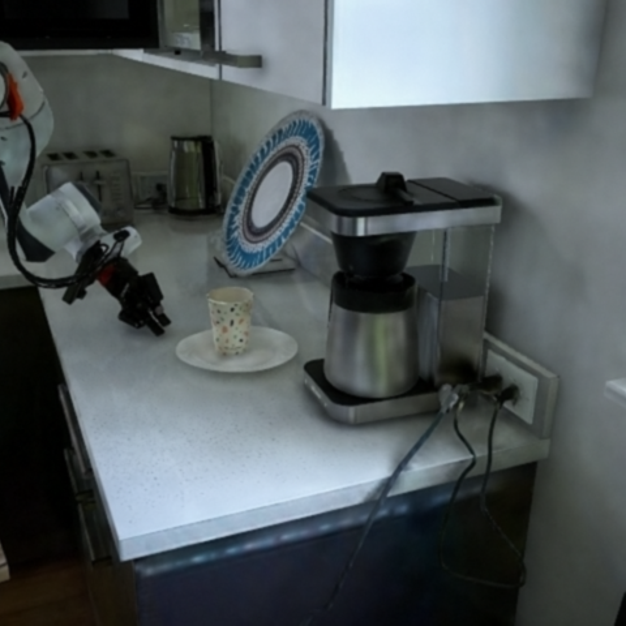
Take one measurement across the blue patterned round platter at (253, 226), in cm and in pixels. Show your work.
True size ~ 43.1 cm
Edge pixels: (238, 276), (306, 110)
Apparent size = sqrt((306 - 238)**2 + (276 - 110)**2) = 179 px
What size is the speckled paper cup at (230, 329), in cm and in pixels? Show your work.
True size ~ 13.3 cm
Edge pixels: (230, 286), (230, 356)
Apparent size = 356 - 286 = 70 px
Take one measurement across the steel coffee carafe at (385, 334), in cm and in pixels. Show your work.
True size ~ 14.2 cm
Edge pixels: (327, 332), (418, 336)
Apparent size = sqrt((418 - 327)**2 + (336 - 332)**2) = 91 px
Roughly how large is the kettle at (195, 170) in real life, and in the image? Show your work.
True size ~ 25.1 cm
Edge pixels: (195, 132), (195, 215)
Apparent size = 215 - 132 = 83 px
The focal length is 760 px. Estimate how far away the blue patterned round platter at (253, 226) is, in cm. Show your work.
Depth = focal length * true size / apparent size = 760 * 43.1 / 179 = 183.0 cm
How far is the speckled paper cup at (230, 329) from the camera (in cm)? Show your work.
Depth = focal length * true size / apparent size = 760 * 13.3 / 70 = 144.4 cm
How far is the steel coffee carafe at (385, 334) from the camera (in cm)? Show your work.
Depth = focal length * true size / apparent size = 760 * 14.2 / 91 = 118.6 cm
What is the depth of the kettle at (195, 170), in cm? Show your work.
Depth = focal length * true size / apparent size = 760 * 25.1 / 83 = 229.8 cm
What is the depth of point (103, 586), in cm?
147.0
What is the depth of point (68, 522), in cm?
218.7
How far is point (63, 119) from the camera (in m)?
2.410
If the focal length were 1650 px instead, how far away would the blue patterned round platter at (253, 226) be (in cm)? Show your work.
Depth = focal length * true size / apparent size = 1650 * 43.1 / 179 = 397.3 cm
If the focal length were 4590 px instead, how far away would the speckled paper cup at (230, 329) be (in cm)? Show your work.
Depth = focal length * true size / apparent size = 4590 * 13.3 / 70 = 872.1 cm
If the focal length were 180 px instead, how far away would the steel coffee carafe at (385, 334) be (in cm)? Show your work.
Depth = focal length * true size / apparent size = 180 * 14.2 / 91 = 28.1 cm
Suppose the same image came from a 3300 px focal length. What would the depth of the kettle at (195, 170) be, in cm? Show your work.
Depth = focal length * true size / apparent size = 3300 * 25.1 / 83 = 998.0 cm
